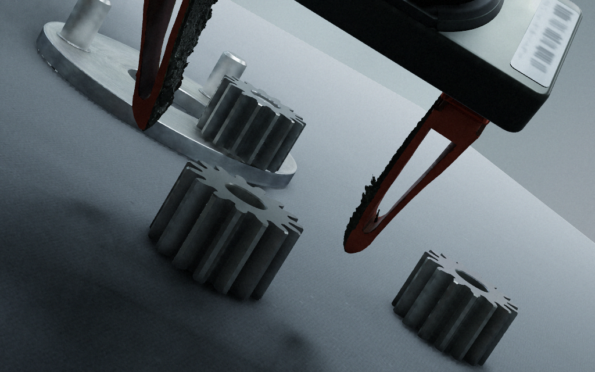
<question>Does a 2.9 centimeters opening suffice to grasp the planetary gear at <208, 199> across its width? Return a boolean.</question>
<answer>False</answer>
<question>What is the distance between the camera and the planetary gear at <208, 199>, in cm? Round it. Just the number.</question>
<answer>31</answer>
